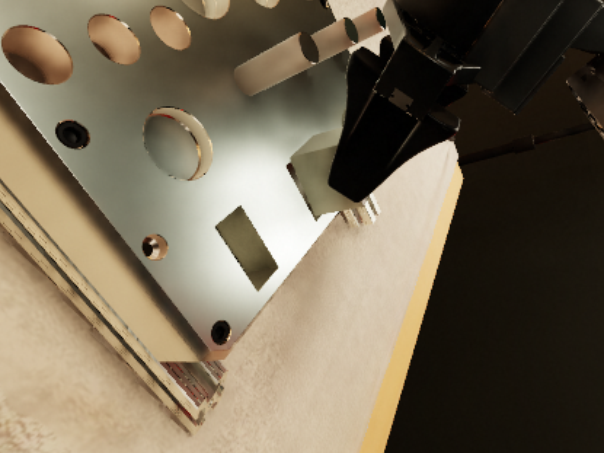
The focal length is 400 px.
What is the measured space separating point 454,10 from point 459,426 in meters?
0.770

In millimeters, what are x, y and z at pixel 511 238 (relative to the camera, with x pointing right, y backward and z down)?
(597, -1049, 33)

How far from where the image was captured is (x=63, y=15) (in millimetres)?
156

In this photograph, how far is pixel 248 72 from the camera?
0.208m

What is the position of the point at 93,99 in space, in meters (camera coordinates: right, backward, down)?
(-0.074, -0.159, -0.047)

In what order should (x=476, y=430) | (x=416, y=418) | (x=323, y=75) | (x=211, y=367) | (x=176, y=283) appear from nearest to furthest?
(x=176, y=283)
(x=211, y=367)
(x=323, y=75)
(x=476, y=430)
(x=416, y=418)

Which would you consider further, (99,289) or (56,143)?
(99,289)

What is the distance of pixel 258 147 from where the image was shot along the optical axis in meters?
0.219

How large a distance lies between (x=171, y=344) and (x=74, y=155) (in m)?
0.083

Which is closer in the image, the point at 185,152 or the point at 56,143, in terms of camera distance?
the point at 56,143

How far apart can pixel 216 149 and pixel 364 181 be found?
0.242 feet

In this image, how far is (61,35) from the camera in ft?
0.506

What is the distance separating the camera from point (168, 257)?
6.67 inches

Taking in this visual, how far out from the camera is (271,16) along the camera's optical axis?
247mm

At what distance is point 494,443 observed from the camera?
655mm

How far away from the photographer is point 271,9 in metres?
0.249

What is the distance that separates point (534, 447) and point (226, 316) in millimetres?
682

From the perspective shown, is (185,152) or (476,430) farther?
(476,430)

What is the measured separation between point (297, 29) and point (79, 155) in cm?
17.4

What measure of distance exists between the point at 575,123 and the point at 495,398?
1186 mm

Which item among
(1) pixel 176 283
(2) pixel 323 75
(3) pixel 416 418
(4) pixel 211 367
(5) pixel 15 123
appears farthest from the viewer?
(3) pixel 416 418

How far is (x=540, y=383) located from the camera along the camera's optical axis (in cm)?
68.7

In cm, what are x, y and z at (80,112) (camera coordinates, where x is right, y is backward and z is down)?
(-7.7, -15.4, -4.1)
